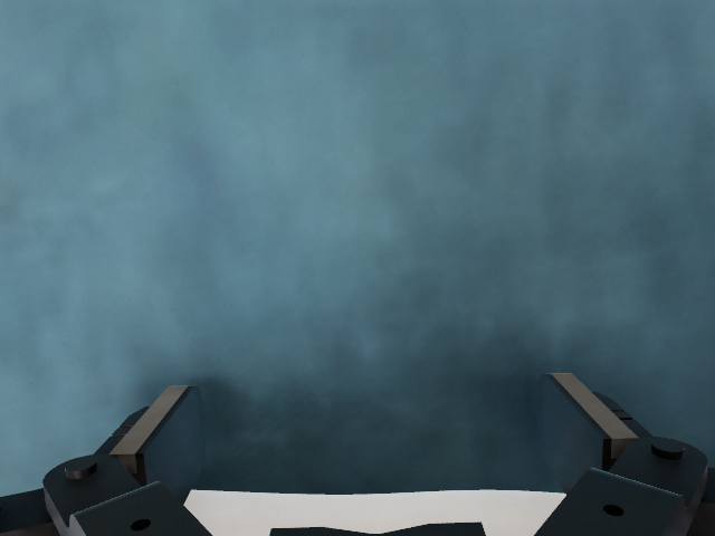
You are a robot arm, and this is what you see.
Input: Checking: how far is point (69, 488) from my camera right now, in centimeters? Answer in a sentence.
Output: The z-distance from the camera to point (69, 488) is 9.2 cm.
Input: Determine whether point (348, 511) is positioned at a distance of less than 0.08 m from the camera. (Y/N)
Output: N.
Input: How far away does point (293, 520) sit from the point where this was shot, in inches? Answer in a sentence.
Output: The depth of point (293, 520) is 4.8 in.
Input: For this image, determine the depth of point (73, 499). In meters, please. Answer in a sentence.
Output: From the viewpoint of this photo, point (73, 499) is 0.089 m away.
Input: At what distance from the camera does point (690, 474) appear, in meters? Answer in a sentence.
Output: Point (690, 474) sits 0.089 m from the camera.
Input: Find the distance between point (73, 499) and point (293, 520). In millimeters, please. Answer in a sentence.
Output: The vector from point (73, 499) to point (293, 520) has a length of 49 mm.
